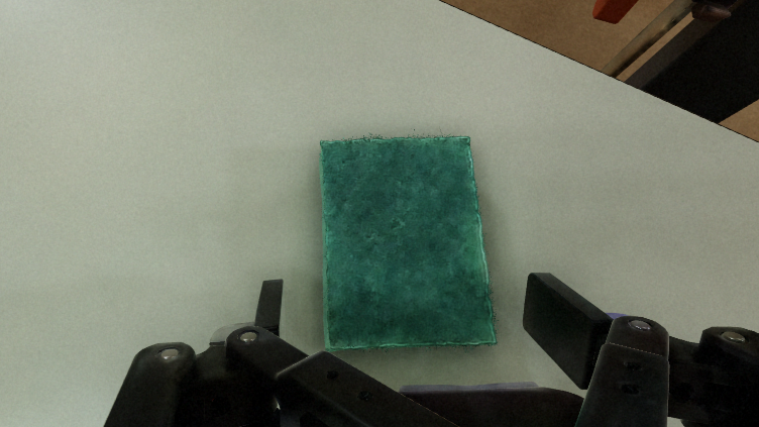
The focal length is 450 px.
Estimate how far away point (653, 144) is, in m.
0.205
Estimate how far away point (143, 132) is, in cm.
19.9
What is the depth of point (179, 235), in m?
0.186
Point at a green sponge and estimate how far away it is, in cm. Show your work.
Pixel: (410, 234)
Endpoints: (401, 137), (411, 348)
Apparent size = √((411 − 401)² + (348 − 137)²) = 211 px
Actual size ≈ 8.1 cm
Distance from the camera = focal length × actual size ÷ apparent size = 450 × 8.1 ÷ 211 = 17.3 cm
